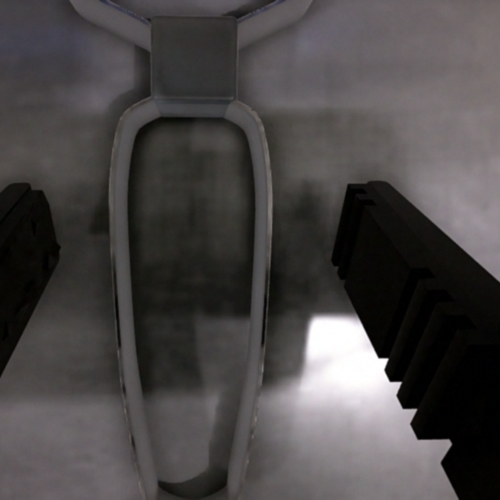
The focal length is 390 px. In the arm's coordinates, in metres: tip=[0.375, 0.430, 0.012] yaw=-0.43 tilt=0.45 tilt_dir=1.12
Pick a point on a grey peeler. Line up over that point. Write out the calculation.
Grey peeler: at (196, 41)
Where the gripper would land: (199, 219)
Gap right in the picture ≈ -0.001 m
Gap up in the picture ≈ 0.030 m
Picture right, in the arm's axes = (cos(yaw), sin(yaw)) = (cos(-0.43), sin(-0.43)) = (0.909, -0.417)
Picture up, in the arm's axes = (-sin(yaw), cos(yaw)) = (0.417, 0.909)
Move = gap right × picture right + gap up × picture up = -0.001 × (0.909, -0.417) + 0.030 × (0.417, 0.909) = (0.012, 0.028) m
Target = tip + move = (0.375, 0.430) + (0.012, 0.028) = (0.387, 0.458) m
Length of the move = √(0.012² + 0.028²) = 0.030 m
Lined up already (within 0.02 m)? 0.030 ≥ 0.02, so no
